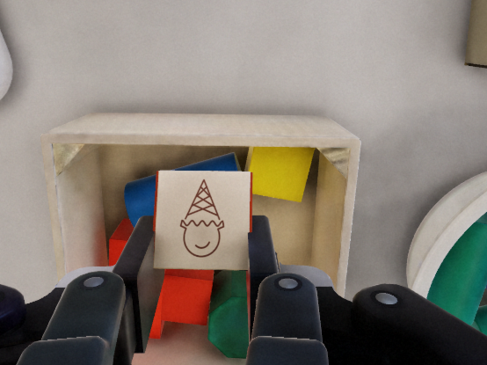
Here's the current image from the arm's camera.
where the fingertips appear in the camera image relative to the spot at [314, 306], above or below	Above.
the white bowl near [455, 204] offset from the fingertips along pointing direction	8 cm.
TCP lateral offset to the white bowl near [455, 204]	12 cm right.
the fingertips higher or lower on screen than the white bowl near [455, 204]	Lower.
